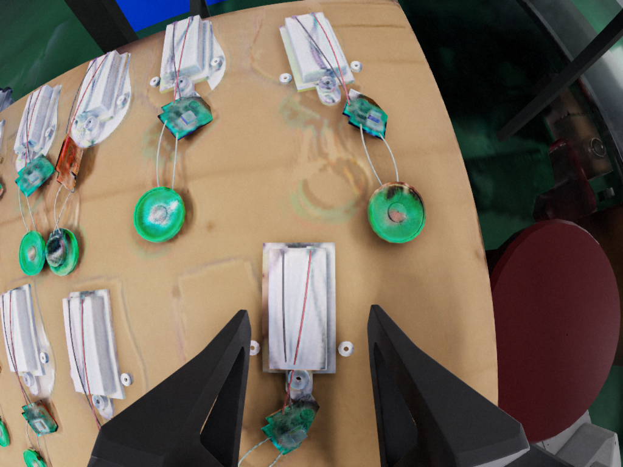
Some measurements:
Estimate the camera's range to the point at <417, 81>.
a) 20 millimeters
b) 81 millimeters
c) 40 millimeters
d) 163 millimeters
d)
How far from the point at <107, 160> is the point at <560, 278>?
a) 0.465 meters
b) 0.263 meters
a)
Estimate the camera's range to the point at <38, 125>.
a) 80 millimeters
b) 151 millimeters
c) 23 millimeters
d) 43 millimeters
b)
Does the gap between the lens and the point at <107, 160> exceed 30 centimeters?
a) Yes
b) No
b)
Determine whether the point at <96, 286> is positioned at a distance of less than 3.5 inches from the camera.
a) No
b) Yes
a)
